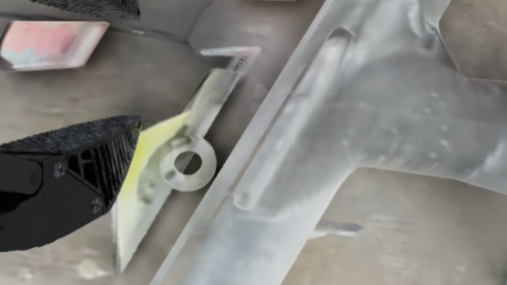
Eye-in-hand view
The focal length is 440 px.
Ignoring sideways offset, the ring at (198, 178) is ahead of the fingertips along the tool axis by 24 mm.
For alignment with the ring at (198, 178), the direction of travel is right.
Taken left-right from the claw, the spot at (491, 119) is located 160 mm right.
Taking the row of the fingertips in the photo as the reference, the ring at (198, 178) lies below it.
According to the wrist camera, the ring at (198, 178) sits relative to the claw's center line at 55 mm down.
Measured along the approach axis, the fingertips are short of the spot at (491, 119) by 16 mm.
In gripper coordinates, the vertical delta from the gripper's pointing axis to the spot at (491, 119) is 23 mm down.
